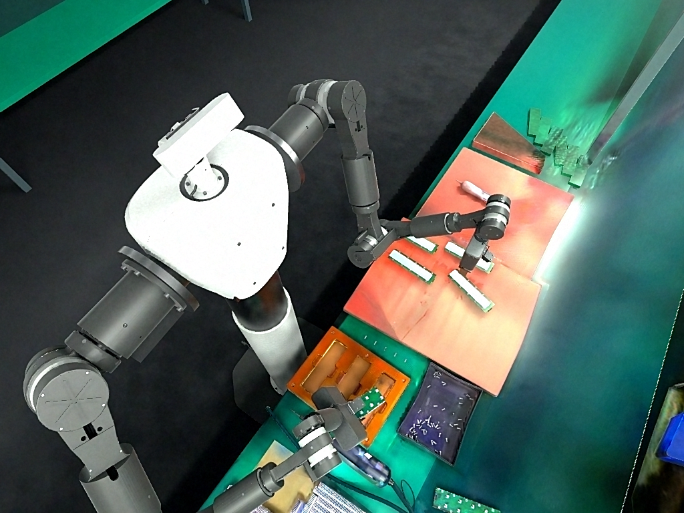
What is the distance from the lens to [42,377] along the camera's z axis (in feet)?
2.065

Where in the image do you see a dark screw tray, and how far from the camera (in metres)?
(433,397), 1.200 metres

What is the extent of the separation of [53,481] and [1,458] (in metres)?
0.274

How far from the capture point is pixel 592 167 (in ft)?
5.343

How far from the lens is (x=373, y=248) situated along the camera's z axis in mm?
1105

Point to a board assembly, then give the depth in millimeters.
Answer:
[483, 305], 1295 millimeters

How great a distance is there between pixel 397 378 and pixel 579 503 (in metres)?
0.548

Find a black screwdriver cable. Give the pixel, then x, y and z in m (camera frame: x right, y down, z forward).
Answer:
(377,499), at (0.090, 0.613, 1.048)

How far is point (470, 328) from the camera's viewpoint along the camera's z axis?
1.288 m

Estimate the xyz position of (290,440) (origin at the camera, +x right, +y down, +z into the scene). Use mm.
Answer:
(-140, 505, 1139)

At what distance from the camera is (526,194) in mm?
1537

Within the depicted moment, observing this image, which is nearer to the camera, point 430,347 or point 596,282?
point 430,347

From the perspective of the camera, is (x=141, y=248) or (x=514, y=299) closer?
(x=514, y=299)

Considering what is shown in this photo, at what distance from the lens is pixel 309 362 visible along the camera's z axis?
1.223 metres

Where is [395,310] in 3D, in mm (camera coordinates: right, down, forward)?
(171, 173, 1320)

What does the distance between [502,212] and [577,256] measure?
2.110 ft

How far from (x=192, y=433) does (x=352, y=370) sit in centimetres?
105.4

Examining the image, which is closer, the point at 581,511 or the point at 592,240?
the point at 581,511

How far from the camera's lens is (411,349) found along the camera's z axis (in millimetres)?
1274

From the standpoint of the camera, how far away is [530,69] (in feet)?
6.350
